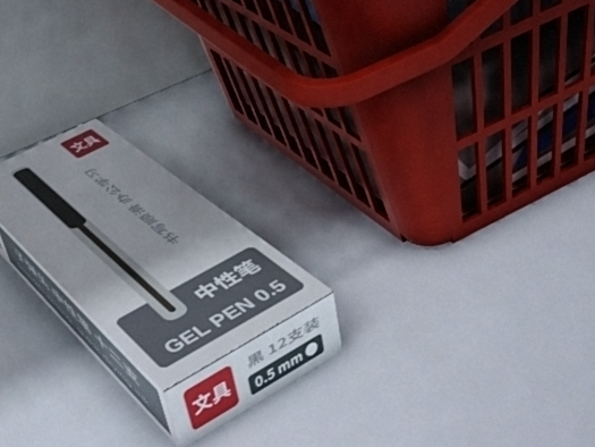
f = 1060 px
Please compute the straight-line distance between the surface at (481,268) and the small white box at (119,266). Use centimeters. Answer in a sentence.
It comes to 10.9 cm.
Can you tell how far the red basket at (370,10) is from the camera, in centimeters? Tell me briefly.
27.6 cm or so.
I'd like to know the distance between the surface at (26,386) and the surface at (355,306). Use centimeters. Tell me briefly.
Estimated: 10.1 cm.
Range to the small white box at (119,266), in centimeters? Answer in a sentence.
It's roughly 31.3 cm from the lens.
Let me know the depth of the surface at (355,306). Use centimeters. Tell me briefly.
Maybe 31.8 cm.
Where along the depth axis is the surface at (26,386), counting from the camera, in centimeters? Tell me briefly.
Depth: 30.9 cm.
